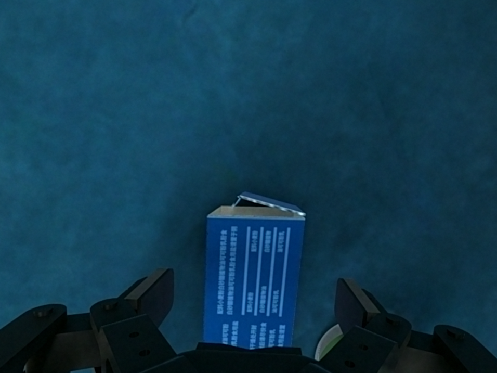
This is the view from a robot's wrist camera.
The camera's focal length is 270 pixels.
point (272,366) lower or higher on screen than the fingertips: Lower.
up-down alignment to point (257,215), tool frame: Up: 1.3 inches.
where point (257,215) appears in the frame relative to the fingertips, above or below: Above.
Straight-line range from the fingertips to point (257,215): 2.1 inches.
